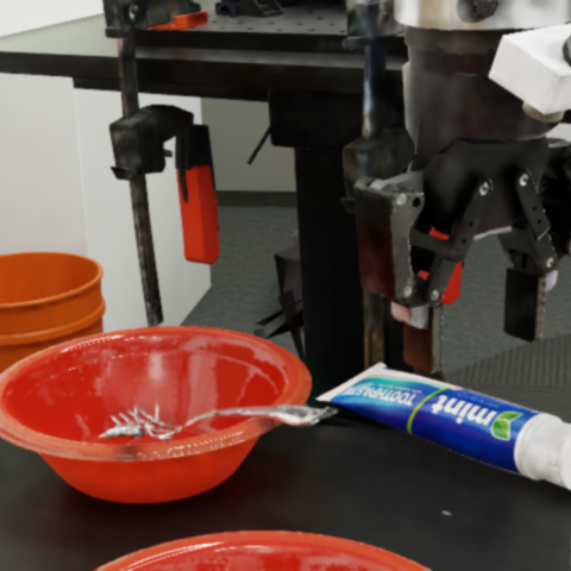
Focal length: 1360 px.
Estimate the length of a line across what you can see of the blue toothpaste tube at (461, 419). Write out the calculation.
Physical span ≈ 3.4 cm
Edges: (452, 450), (471, 390)
Span in the image = √((471 - 452)² + (450 - 390)²) = 63 px
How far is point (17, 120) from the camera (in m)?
2.539
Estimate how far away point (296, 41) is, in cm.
91.4
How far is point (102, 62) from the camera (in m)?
0.976
